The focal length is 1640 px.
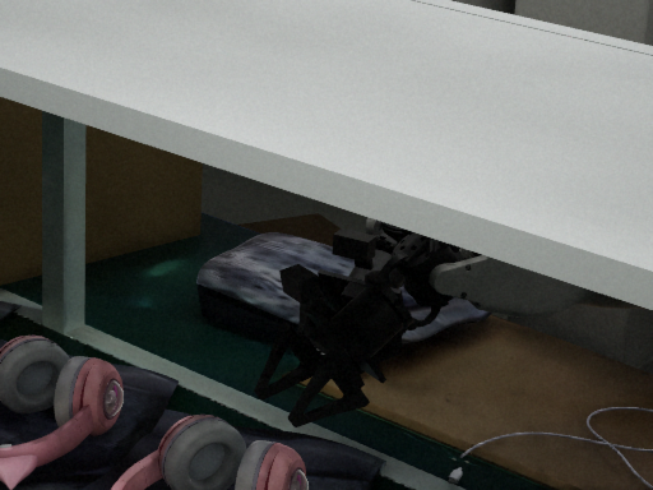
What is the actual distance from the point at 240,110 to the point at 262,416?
72.2 centimetres

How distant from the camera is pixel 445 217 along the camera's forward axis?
109.5 cm

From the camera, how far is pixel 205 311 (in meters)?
2.174

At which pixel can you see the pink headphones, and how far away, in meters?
(38, 364), 1.882 meters

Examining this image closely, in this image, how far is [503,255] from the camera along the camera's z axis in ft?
3.521

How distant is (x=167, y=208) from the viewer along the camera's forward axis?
240.8 centimetres

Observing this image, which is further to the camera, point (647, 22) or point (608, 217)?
point (647, 22)

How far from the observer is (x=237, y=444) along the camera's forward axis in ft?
5.663

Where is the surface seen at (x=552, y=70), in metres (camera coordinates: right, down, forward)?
(0.199, -0.153, 1.439)

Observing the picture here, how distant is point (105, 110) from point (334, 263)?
3.313 feet

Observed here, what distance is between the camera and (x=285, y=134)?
122.3cm

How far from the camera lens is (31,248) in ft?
7.424

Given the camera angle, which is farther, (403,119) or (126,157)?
(126,157)

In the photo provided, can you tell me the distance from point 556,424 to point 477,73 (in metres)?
0.658

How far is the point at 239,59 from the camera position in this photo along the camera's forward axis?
141.5 cm

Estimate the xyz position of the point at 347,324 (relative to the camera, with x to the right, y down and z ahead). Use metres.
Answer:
(0.021, 0.081, 1.665)

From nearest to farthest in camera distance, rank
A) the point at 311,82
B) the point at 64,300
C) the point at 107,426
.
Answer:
the point at 311,82 < the point at 107,426 < the point at 64,300

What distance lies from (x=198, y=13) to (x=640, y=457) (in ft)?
2.437
